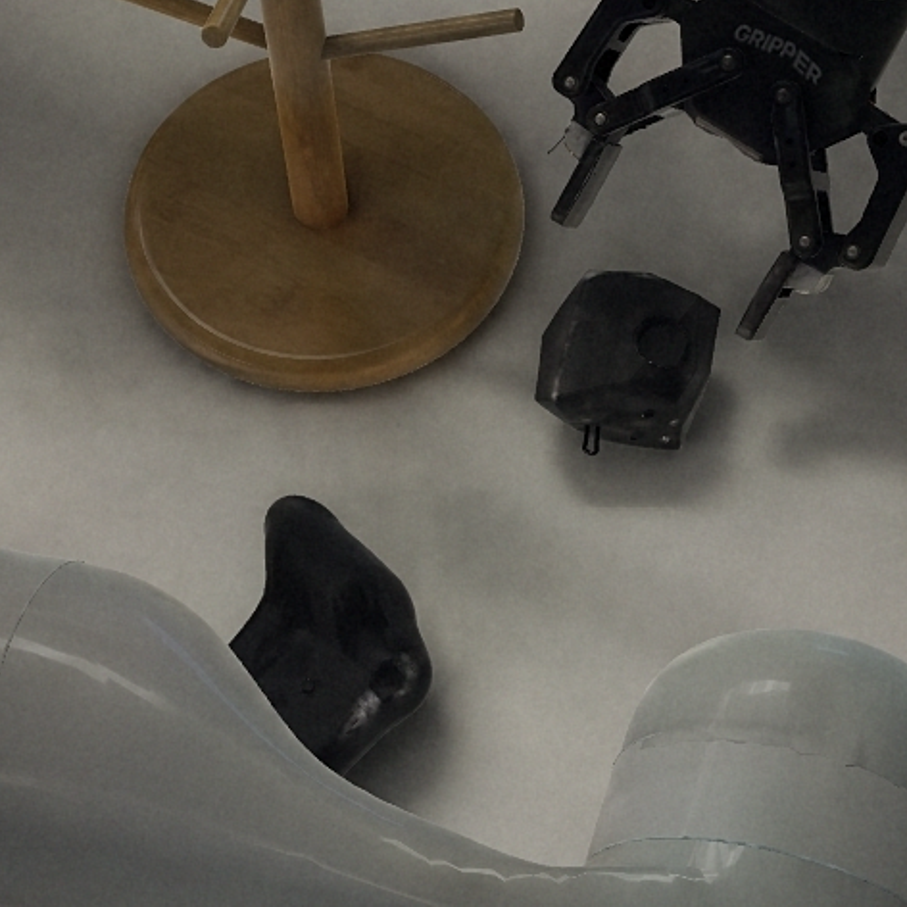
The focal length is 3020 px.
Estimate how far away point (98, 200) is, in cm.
126.8
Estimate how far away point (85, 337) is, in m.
1.236
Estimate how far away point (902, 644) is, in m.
1.170
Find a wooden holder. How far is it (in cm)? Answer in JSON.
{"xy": [277, 277], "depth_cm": 123.2}
